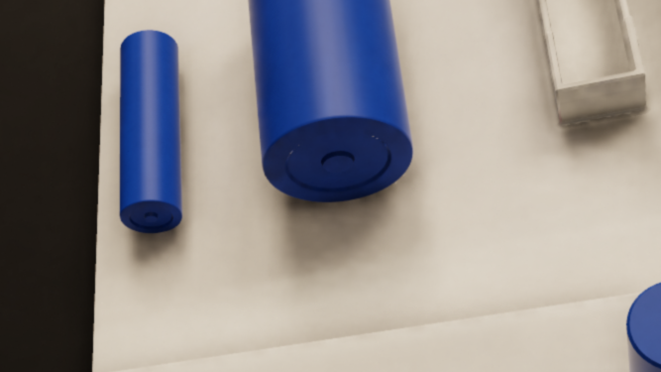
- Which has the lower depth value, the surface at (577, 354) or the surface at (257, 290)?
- the surface at (577, 354)
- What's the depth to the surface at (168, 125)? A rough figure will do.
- 29 cm
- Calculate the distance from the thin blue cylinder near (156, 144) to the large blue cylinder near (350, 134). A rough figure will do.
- 5 cm
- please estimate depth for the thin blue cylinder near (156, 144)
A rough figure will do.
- 29 cm
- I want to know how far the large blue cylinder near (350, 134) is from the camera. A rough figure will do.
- 26 cm
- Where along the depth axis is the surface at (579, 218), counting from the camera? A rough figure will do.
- 27 cm
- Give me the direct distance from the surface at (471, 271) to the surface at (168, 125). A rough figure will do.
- 8 cm
